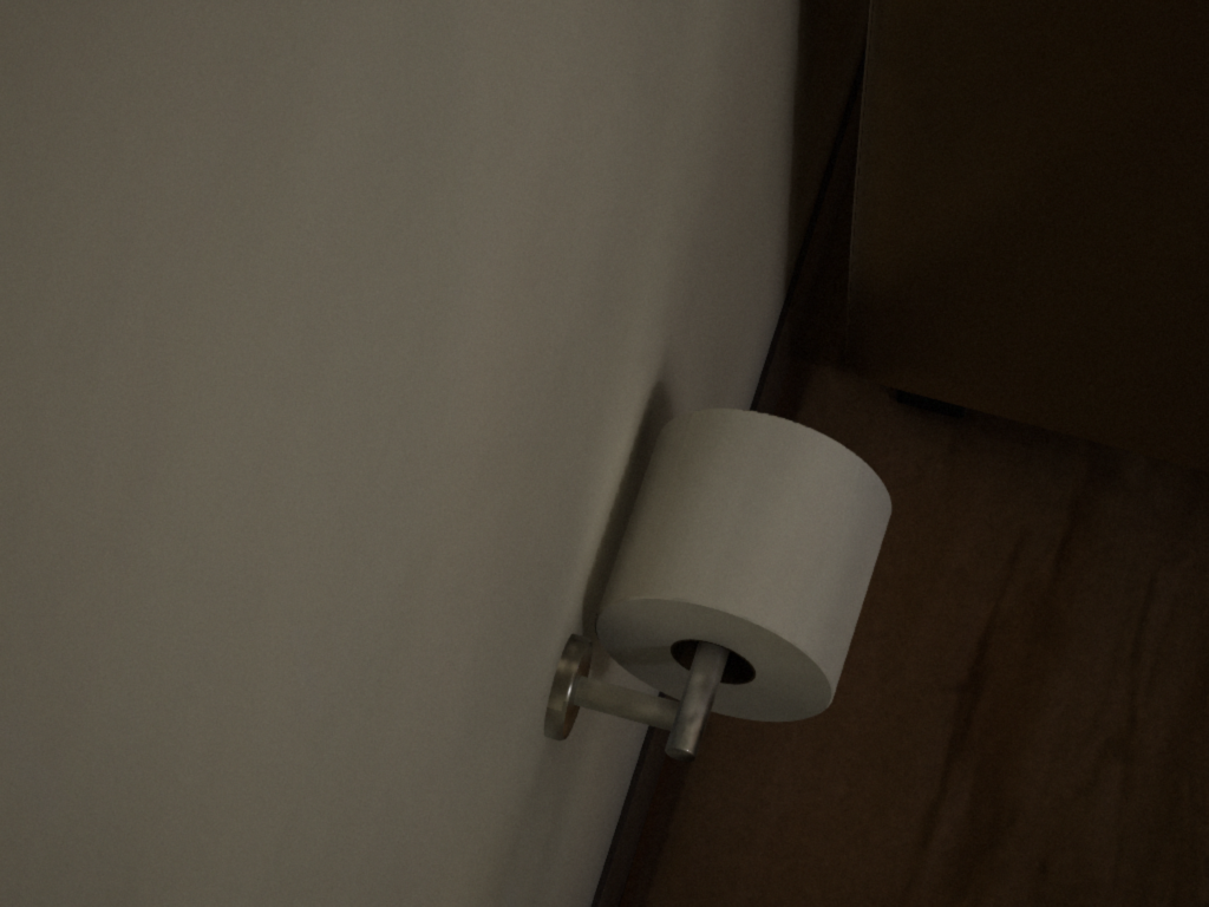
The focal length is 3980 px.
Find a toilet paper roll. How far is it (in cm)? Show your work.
Location: (726, 522)
Edges: (628, 525), (862, 603)
Apparent size = √((862 - 628)² + (603 - 525)²) = 247 px
Actual size ≈ 11.6 cm
Depth = focal length · actual size / apparent size = 3980 · 11.6 / 247 = 186.9 cm
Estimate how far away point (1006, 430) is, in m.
2.449
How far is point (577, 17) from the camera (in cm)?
145.3
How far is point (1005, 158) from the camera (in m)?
2.093
